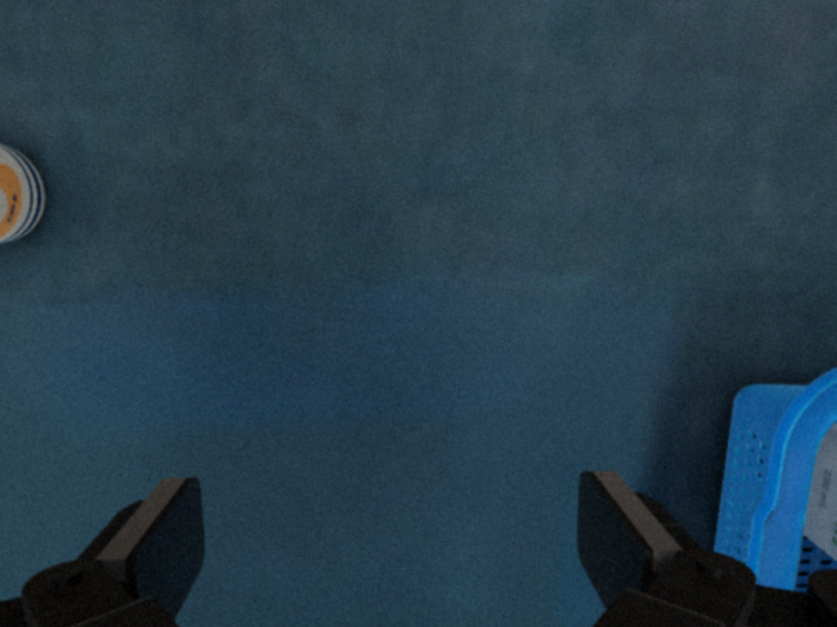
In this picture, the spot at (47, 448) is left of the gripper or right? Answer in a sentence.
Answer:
To grasp the spot at (47, 448), the jaws have to slide left.
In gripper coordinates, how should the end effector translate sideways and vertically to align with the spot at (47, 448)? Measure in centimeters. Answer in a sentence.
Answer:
In gripper coordinates, pointing the fingers straight at the spot at (47, 448) calls for a shift of 19.0 cm left and 6.3 cm down.
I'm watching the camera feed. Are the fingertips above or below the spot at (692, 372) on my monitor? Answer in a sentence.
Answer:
In the photo, the fingertips are below the spot at (692, 372).
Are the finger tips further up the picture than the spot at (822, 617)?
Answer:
Yes.
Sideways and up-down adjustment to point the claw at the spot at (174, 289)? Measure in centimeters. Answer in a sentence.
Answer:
Depth aside, aligning with the spot at (174, 289) needs a move of 11.5 cm left and 2.6 cm up.
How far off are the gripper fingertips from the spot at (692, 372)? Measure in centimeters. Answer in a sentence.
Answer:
The gap between the jaw tips and the spot at (692, 372) is about 26.0 cm.
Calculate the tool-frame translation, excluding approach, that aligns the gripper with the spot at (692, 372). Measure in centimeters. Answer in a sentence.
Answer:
Aligning the claw with the spot at (692, 372) in the end effector's frame takes 16.5 cm right and 2.0 cm down.
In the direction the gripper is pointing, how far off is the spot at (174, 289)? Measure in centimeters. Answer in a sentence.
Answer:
The remaining forward travel before the fingers are even with the spot at (174, 289) is 19.8 cm.
